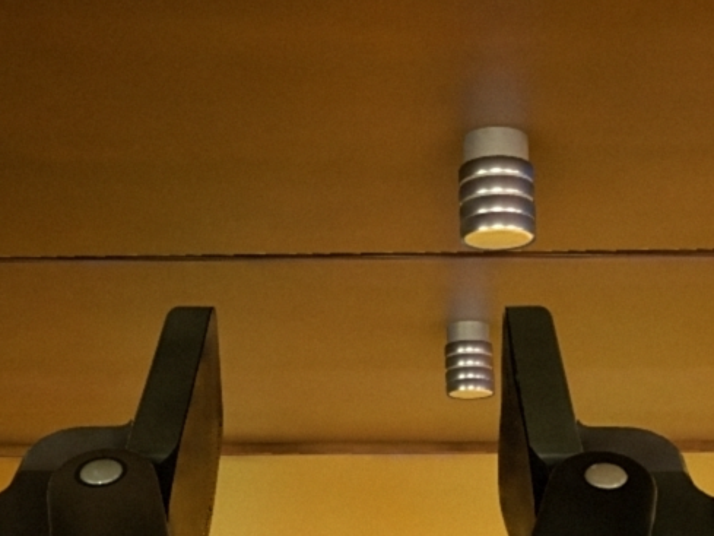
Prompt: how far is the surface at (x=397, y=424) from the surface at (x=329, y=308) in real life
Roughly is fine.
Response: 6 in

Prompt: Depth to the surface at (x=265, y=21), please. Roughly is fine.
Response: 8 in

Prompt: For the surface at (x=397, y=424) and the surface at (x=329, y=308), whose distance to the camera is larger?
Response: The surface at (x=397, y=424)

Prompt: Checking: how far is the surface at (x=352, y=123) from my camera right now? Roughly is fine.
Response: 9 in

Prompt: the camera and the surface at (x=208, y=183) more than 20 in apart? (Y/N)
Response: N

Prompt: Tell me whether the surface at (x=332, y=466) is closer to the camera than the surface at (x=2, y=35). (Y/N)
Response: N

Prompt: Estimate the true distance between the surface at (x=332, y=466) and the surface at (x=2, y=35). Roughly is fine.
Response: 14 in

